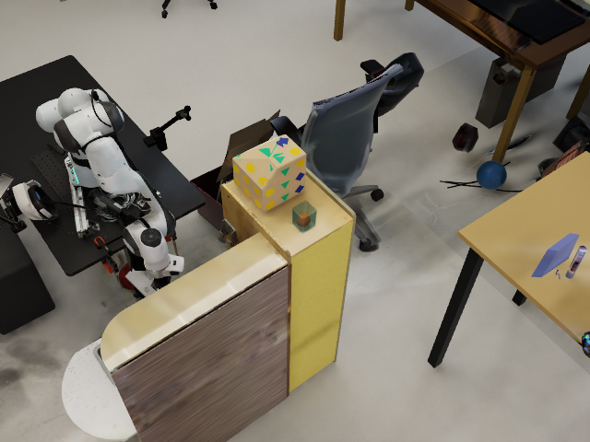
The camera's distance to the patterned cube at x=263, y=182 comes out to 2.0 metres.
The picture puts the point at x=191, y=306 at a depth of 1.9 metres.
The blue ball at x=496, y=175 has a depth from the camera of 3.4 metres.
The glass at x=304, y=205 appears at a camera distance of 2.0 metres.
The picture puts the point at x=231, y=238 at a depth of 2.3 metres.
